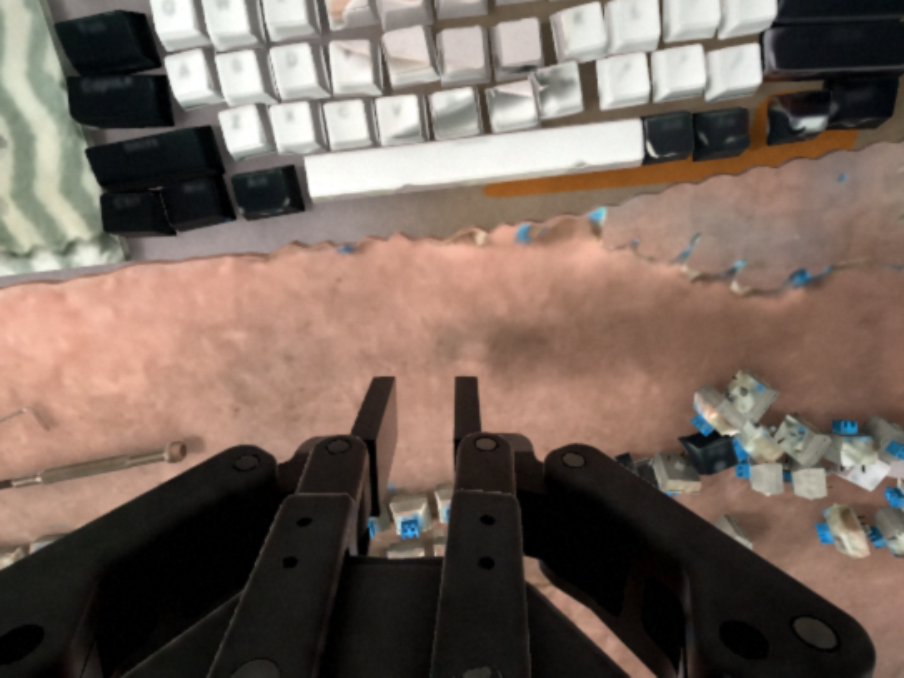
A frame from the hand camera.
<question>How far forward, along the gripper's axis, is the switch located at (901, 538) from the tips of the jaws?</question>
<answer>30 mm</answer>
<question>From the fingertips, how far forward (along the gripper axis) is the point at (230, 229)?</question>
<answer>39 mm</answer>
<question>How far ahead, along the approach direction, is the point at (298, 418) from the gripper fingers?</question>
<answer>38 mm</answer>
<question>What planar nudge makes the fingers point straight at the switch located at (901, 538)?</question>
<answer>right: 183 mm, then down: 72 mm</answer>
<question>For the point at (298, 418), give the up-or-down offset from the gripper's boresight in the wrist image.</question>
<answer>down: 25 mm</answer>
<question>Which side of the fingers is the point at (298, 418) on, and how far over?</question>
<answer>left: 52 mm</answer>
<question>Is the gripper currently to the right of the point at (230, 229), so that it must move left? Return a boolean.</question>
<answer>true</answer>
